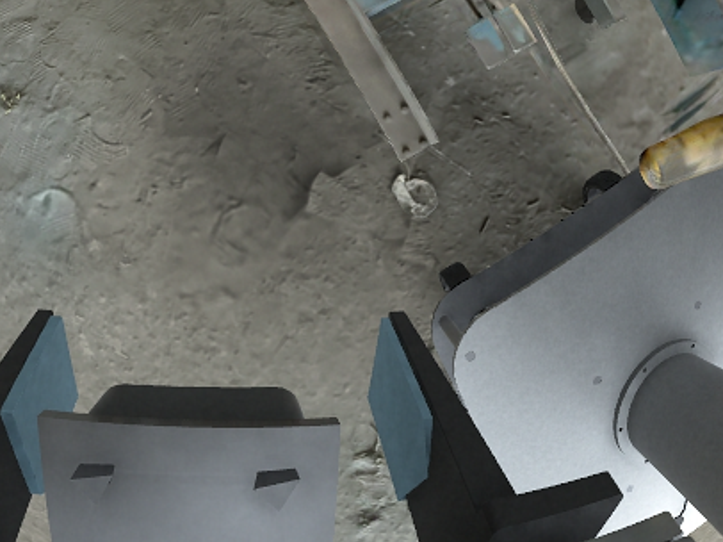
Prompt: Relative to the camera, is pixel <326, 264> farther off than the yellow handled file @ <668, 161>? Return JSON.
Response: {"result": true}

Prompt: From where this photo was taken, how far away is pixel <173, 170> (centimeters)? Return JSON.
Response: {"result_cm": 98.9}

Prompt: Between pixel <292, 414> and pixel <617, 73>, which is at greater depth? Return JSON.
Response: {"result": "pixel <617, 73>"}

Prompt: Roughly how far is pixel <173, 170> from the yellow handled file @ <668, 161> in the actual scene (centimeters)? Return JSON.
Response: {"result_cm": 93.2}

Prompt: If you stretched a string from pixel <617, 73> straight to pixel <95, 41>, how long would it be (centimeters)? Return JSON.
Response: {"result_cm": 114.2}

